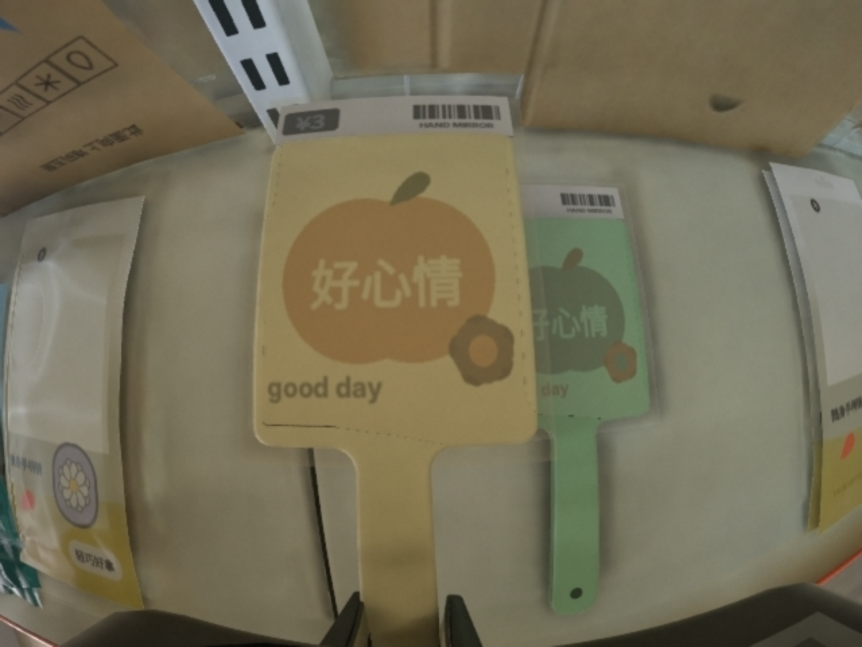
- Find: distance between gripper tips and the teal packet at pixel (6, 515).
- 26.8 centimeters.
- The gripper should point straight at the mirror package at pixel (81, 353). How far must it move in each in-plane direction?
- Left by 17.6 centimeters; up by 4.2 centimeters.
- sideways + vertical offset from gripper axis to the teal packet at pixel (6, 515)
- Left by 26.1 centimeters; down by 5.2 centimeters.
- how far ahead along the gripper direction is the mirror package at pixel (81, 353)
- 8.1 centimeters.
